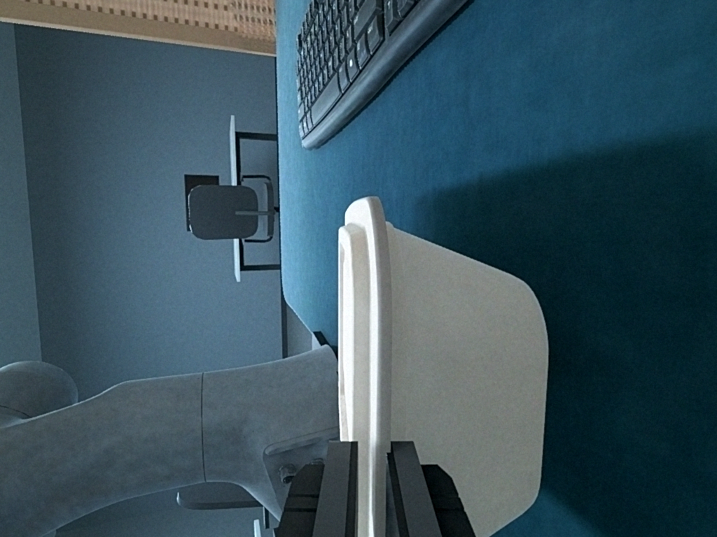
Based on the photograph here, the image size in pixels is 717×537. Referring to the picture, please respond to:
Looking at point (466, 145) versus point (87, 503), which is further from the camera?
point (87, 503)

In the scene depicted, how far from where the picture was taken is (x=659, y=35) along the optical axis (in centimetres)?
11.7

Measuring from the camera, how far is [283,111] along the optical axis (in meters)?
0.783

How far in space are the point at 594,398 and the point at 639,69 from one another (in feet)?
0.355

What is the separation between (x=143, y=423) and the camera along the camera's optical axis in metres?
0.372

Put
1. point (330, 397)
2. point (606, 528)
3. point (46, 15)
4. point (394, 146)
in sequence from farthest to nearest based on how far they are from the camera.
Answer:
point (46, 15)
point (330, 397)
point (394, 146)
point (606, 528)

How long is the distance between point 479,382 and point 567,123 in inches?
4.11

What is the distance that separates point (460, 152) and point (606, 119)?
87 mm

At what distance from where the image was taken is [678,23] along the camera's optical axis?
112 mm

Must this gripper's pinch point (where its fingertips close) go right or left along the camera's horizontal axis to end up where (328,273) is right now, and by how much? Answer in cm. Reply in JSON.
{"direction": "left", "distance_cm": 4.0}

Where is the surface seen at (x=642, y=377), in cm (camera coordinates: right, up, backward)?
(8.8, -3.4, -12.6)

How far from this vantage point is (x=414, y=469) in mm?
81

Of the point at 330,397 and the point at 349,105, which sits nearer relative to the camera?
the point at 349,105

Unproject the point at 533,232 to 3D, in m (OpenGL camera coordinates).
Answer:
(0.072, 0.015, -0.168)

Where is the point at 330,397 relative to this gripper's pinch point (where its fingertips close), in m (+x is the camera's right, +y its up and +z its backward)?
(-0.032, -0.082, -0.326)

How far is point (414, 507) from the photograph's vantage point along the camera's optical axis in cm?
7.0

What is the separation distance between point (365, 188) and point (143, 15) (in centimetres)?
74.2

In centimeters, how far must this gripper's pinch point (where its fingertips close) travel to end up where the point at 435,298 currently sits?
4.7

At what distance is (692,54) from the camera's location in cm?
10.9

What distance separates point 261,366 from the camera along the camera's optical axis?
1.467 ft

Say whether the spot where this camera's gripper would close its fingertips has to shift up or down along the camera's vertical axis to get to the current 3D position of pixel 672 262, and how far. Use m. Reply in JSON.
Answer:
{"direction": "up", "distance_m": 0.052}

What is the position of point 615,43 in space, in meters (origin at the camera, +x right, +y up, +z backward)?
(0.083, 0.072, -0.130)

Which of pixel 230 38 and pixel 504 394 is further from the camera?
pixel 230 38

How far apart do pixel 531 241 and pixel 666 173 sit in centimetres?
5.7

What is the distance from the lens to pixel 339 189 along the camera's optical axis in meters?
0.437

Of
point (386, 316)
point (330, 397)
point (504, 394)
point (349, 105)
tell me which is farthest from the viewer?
point (330, 397)

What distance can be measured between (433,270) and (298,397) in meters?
0.344
